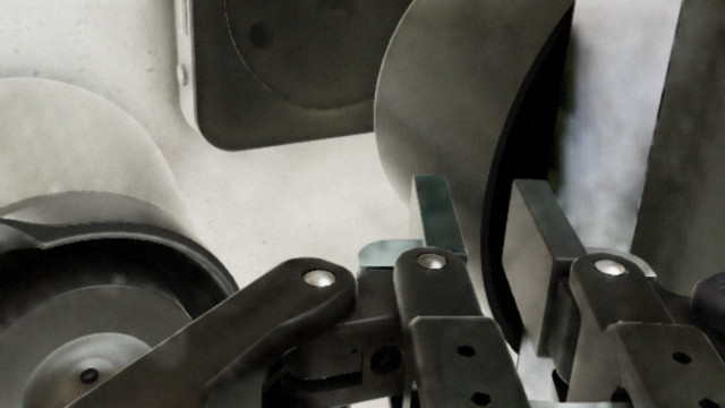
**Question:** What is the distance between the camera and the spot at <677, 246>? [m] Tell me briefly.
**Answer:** Close to 0.160 m.

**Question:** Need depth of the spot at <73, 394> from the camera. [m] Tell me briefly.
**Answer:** It's about 0.296 m away.

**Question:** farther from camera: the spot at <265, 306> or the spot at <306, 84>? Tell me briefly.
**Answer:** the spot at <306, 84>

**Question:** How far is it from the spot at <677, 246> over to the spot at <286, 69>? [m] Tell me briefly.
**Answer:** They're about 0.310 m apart.

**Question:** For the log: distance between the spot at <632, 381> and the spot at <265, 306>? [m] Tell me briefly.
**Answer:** roughly 0.050 m

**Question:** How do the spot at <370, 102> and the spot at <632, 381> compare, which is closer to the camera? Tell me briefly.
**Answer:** The spot at <632, 381> is in front.

